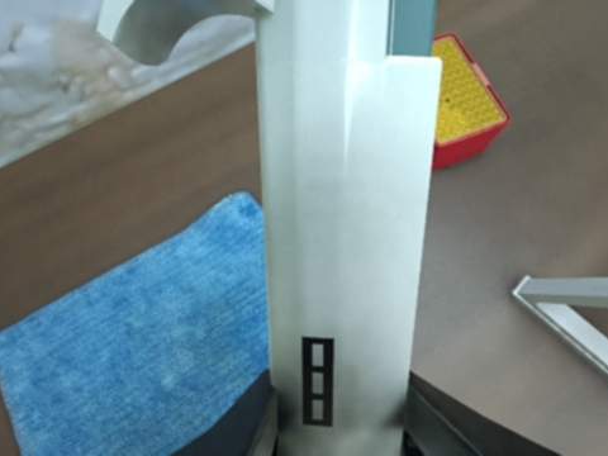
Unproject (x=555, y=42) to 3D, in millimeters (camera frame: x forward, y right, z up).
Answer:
(484, 320, 236)

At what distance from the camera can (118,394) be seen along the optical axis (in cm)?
34.7

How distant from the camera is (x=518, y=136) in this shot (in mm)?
440

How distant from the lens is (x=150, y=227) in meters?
0.402

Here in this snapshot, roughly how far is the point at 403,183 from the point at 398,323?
2.7cm

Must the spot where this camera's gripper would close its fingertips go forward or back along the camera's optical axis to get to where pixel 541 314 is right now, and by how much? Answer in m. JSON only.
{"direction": "forward", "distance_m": 0.269}

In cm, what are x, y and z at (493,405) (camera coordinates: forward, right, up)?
(34.9, 17.4, -16.3)

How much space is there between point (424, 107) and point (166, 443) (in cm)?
37.3

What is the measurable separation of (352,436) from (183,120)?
1.416ft

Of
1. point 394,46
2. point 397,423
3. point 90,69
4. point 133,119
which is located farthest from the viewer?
point 133,119

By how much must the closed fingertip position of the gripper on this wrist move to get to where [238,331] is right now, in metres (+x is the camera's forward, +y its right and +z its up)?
(0.270, -0.071, -0.059)

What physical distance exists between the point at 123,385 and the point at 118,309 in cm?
7.1

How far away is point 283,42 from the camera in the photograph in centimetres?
5.7

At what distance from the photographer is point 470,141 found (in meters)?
0.378

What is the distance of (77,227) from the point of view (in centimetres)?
40.1

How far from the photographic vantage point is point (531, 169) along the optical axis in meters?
0.426

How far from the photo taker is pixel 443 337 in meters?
0.368

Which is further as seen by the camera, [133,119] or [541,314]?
[133,119]

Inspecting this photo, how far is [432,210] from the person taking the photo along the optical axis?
1.344ft

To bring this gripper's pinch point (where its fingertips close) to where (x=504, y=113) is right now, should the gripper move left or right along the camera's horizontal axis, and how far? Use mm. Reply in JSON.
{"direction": "right", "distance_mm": 193}

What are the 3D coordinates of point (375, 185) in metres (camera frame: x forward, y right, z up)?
(0.062, 0.012, 0.007)

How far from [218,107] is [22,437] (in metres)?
0.379

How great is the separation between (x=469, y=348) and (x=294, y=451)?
0.335m

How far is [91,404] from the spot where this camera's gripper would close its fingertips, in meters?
0.341

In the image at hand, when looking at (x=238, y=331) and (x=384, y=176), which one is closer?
(x=384, y=176)

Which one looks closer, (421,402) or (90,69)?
(421,402)

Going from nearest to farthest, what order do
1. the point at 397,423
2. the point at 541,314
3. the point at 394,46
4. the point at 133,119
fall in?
the point at 394,46, the point at 397,423, the point at 541,314, the point at 133,119
